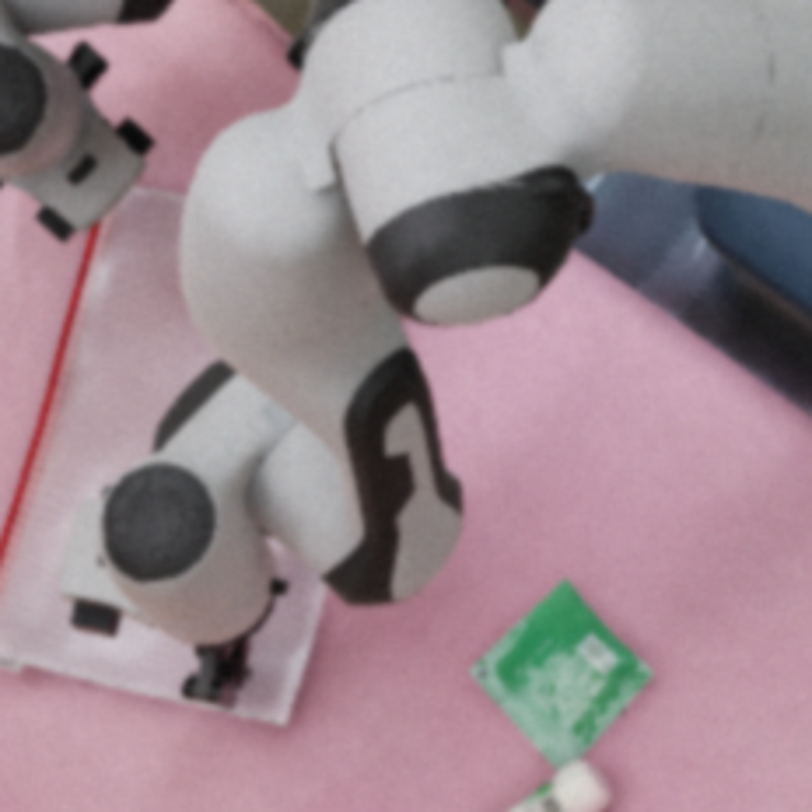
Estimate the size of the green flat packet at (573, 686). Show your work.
True size ≈ 9.2 cm
Edge pixels: (517, 626), (608, 724)
Size in pixels = √((608 - 517)² + (724 - 626)²) = 134 px
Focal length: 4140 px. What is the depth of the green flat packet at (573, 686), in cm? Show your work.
Distance from the camera = focal length × true size / size in pixels = 4140 × 9.2 / 134 = 284.2 cm
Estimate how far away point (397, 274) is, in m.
2.15
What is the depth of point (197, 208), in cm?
221.8
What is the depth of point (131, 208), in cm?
288.7
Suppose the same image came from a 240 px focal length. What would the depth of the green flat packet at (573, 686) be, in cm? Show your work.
Distance from the camera = focal length × true size / size in pixels = 240 × 9.2 / 134 = 16.5 cm
